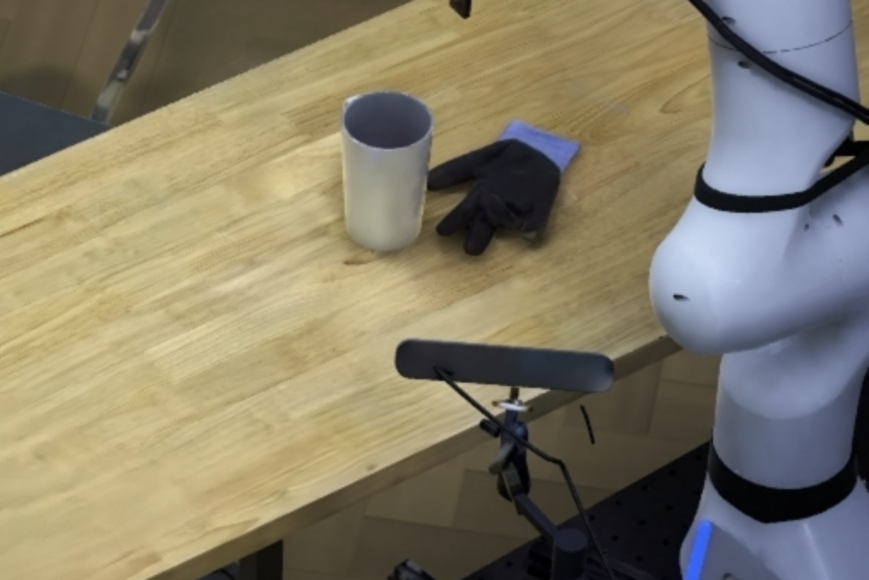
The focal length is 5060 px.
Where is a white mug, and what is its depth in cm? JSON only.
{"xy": [395, 181], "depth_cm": 453.6}
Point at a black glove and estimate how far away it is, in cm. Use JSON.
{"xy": [504, 189], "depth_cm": 464.5}
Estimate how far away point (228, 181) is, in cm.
467.3
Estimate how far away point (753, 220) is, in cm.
381.9
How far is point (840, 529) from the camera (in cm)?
401.0
